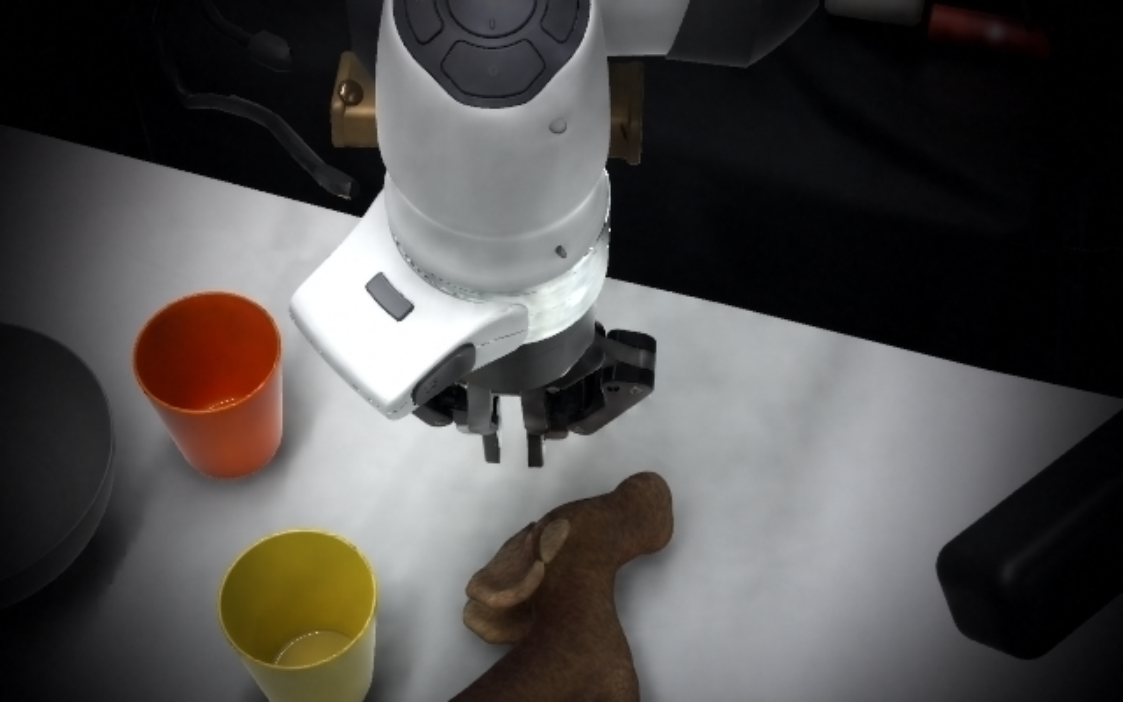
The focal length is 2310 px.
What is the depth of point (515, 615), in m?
1.174
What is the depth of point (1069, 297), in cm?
135.9
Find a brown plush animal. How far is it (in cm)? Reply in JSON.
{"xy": [541, 597], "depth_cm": 115.1}
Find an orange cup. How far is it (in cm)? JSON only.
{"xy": [185, 353], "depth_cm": 124.1}
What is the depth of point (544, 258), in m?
0.874
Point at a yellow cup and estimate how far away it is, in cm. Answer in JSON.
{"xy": [286, 615], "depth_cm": 117.4}
